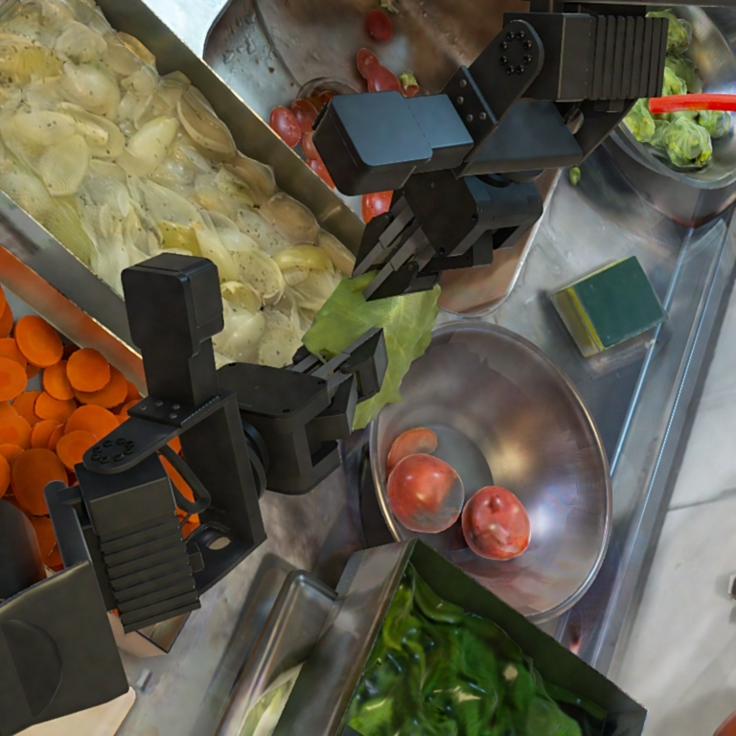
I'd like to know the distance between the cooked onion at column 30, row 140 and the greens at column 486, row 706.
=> about 52.6 cm
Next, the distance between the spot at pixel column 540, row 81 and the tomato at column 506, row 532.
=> about 50.0 cm
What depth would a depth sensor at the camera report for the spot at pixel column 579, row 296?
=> about 119.3 cm
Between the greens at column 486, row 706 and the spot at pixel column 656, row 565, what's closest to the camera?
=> the greens at column 486, row 706
